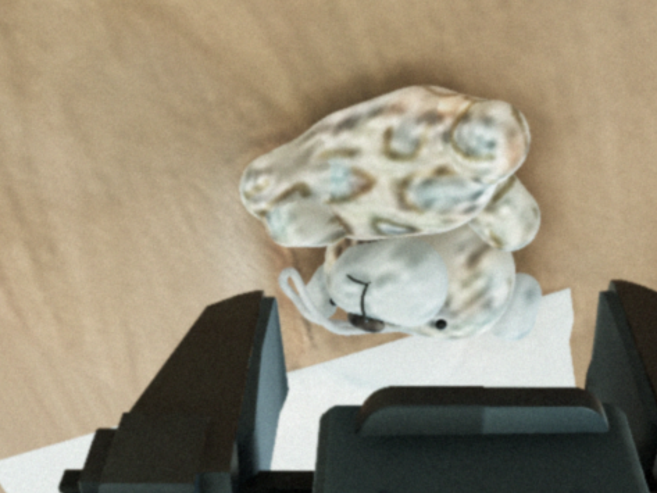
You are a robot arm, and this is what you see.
The z-distance from the camera to the leopard plush toy at pixel (x=449, y=229) is 8.0 inches.
The vector from the point at (x=311, y=113) to the leopard plush toy at pixel (x=449, y=229) has a length of 1.6 inches.
In this image, the depth of the point at (x=461, y=86) is roughly 8.3 inches.
From where the picture was taken, the point at (x=42, y=67) is about 8.3 inches away.
When the point at (x=597, y=167) and the point at (x=342, y=454) are compared by camera distance, the farther is the point at (x=597, y=167).
Between the point at (x=486, y=429) and the point at (x=257, y=42), the one more in the foreground is the point at (x=486, y=429).
The point at (x=342, y=454) lies at a distance from the point at (x=42, y=67) of about 5.9 inches.
The straight-line distance between the point at (x=486, y=429) and the point at (x=597, y=167) is 5.8 inches.
